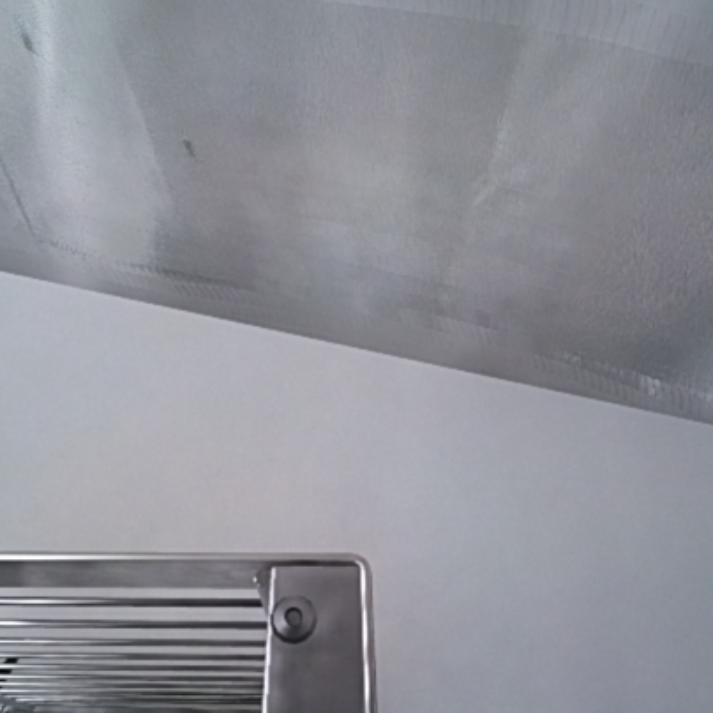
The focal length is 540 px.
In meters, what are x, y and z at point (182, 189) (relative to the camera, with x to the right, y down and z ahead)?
(-0.143, -0.133, 0.442)

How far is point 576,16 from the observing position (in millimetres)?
323

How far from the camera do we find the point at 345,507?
346mm

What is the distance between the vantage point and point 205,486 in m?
0.342

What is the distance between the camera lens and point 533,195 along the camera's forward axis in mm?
407

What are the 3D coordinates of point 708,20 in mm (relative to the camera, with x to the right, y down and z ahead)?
(181, -173, 308)

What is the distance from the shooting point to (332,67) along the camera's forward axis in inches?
14.02

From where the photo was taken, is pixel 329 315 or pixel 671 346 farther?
pixel 329 315

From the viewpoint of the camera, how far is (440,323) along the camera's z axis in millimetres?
525

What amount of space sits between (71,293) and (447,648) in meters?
0.378

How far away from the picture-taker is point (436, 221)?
44.0cm

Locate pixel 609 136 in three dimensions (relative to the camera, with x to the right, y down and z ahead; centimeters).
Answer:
(15.7, -13.6, 36.3)

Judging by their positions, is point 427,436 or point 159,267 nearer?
point 427,436

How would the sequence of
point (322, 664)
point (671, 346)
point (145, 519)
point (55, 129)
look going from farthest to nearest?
point (671, 346), point (55, 129), point (145, 519), point (322, 664)

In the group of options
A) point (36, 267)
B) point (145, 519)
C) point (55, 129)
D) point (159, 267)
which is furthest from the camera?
point (36, 267)

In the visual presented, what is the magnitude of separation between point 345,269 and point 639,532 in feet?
1.006

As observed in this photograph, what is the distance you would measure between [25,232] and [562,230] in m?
0.500

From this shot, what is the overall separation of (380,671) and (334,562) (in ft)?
0.834

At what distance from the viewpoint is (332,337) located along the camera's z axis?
1.879 ft

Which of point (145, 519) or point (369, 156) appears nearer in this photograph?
point (145, 519)

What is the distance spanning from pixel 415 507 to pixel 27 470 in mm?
253

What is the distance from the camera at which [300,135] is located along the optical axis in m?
0.396

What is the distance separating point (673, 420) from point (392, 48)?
329 millimetres
